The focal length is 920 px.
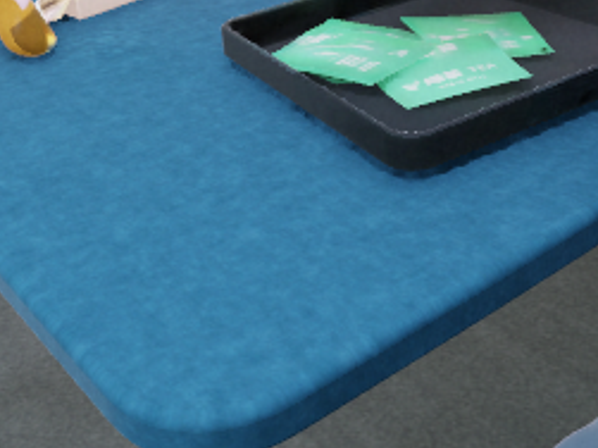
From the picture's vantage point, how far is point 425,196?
0.567 metres

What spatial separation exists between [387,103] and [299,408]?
0.302 m

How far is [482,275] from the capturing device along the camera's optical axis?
1.630 feet

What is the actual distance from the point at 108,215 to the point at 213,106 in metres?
0.162

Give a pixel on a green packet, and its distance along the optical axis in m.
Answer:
(318, 51), 0.741 m

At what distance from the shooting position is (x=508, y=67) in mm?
683

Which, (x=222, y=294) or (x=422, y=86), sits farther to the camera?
(x=422, y=86)

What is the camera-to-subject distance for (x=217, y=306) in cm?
49.1

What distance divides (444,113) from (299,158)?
11.3cm

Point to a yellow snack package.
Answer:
(27, 27)

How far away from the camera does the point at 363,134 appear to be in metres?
0.603

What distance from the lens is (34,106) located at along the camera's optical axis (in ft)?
2.421

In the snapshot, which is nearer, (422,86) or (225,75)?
(422,86)

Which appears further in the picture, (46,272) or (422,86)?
(422,86)

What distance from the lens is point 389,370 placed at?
47.1cm

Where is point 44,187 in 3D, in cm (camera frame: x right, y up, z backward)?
(-17.4, 2.5, -61.9)

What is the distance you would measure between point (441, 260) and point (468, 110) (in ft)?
0.595

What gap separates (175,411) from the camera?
427 mm

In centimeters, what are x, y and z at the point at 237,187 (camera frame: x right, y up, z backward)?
(-4.0, 2.4, -59.7)
